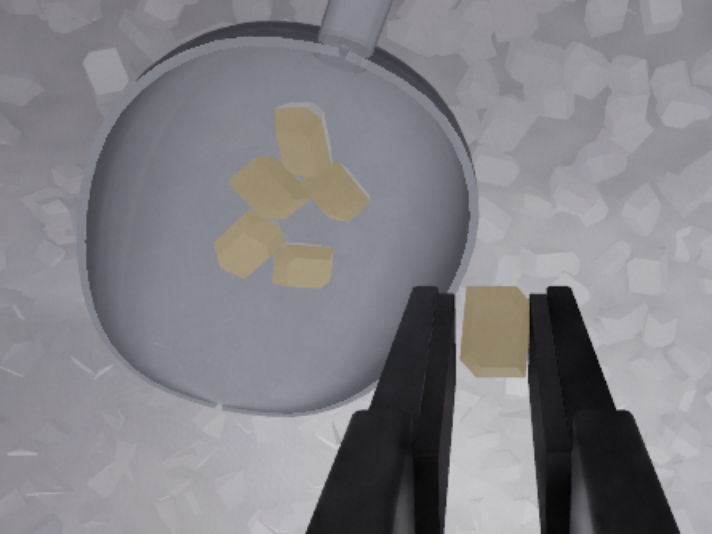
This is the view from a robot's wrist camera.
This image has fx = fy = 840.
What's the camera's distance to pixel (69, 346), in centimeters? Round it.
around 29 centimeters
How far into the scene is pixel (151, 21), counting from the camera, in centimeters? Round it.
around 20 centimeters
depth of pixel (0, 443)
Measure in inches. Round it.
around 12 inches
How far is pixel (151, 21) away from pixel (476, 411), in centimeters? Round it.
around 14 centimeters
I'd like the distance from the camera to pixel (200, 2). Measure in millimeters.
around 198 millimeters
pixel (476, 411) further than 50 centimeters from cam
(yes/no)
no
